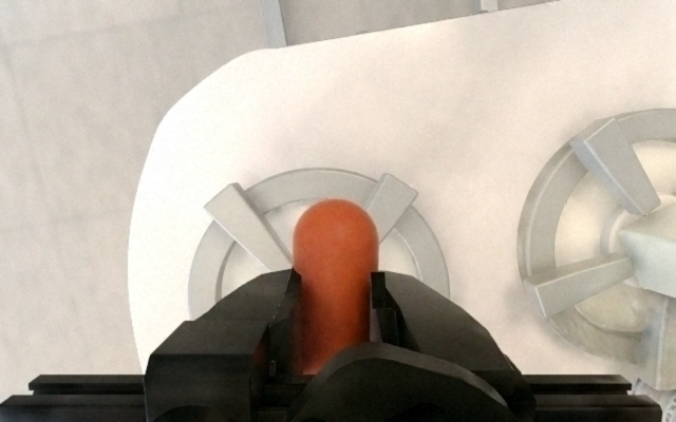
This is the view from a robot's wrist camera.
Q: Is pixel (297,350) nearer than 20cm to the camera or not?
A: yes
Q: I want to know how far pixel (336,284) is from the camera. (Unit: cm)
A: From where the picture was taken, pixel (336,284) is about 8.6cm away.
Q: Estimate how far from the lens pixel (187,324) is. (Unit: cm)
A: The z-distance from the camera to pixel (187,324) is 6.3cm.
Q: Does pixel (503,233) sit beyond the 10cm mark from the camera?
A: yes
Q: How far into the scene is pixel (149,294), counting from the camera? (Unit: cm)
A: From the viewpoint of this photo, pixel (149,294) is 19.3cm away.
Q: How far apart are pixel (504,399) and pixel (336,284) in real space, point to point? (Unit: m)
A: The 3D distance between pixel (504,399) and pixel (336,284) comes to 0.043m.
